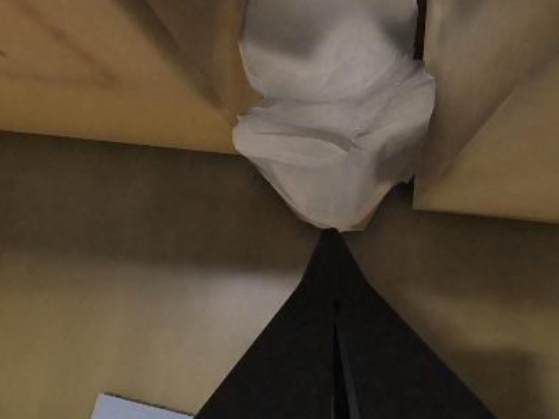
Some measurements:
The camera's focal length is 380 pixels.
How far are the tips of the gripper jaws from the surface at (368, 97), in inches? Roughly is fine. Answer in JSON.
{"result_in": 2}
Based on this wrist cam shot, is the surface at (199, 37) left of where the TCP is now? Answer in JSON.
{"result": true}
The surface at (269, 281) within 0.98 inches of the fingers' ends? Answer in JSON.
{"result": false}
